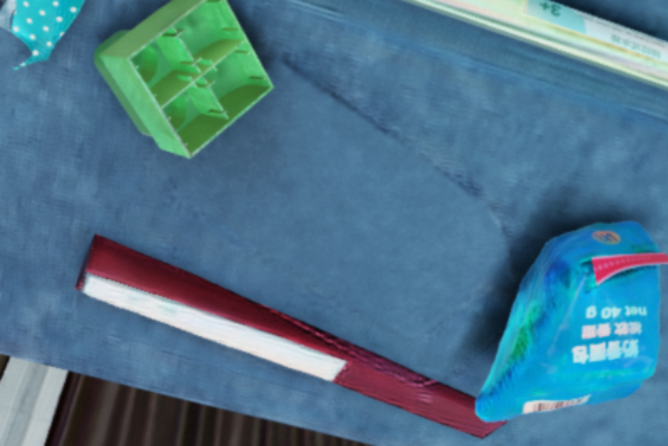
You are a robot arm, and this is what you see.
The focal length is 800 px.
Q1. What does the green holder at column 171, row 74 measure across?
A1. Maybe 8 centimetres.

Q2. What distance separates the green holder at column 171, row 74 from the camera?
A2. 43 centimetres, roughly.

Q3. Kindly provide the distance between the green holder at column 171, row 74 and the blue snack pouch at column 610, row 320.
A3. About 27 centimetres.

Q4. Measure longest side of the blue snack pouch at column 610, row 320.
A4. Roughly 12 centimetres.

